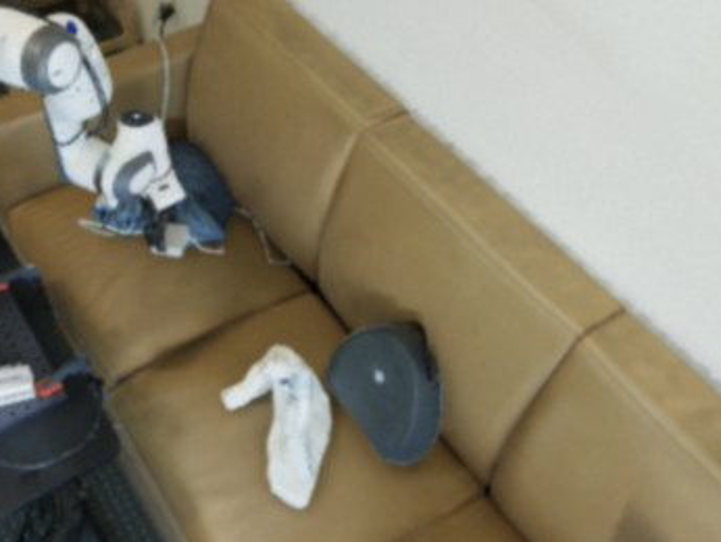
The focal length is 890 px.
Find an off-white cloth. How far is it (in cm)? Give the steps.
Position in the image: (292, 495)
Edges: (256, 362), (316, 475)
Span in pixels = sqrt((316 - 256)**2 + (475 - 362)**2) = 128 px
Physical span ~ 24.5 cm
Depth = focal length * physical span / span in pixels = 890 * 24.5 / 128 = 170.4 cm
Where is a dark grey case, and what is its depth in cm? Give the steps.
Position in the image: (399, 399)
Edges: (356, 331), (435, 437)
Span in pixels = sqrt((435 - 356)**2 + (437 - 331)**2) = 132 px
Physical span ~ 24.4 cm
Depth = focal length * physical span / span in pixels = 890 * 24.4 / 132 = 164.5 cm
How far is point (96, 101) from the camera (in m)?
1.50
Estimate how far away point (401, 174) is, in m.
1.71
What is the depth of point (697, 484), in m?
1.29
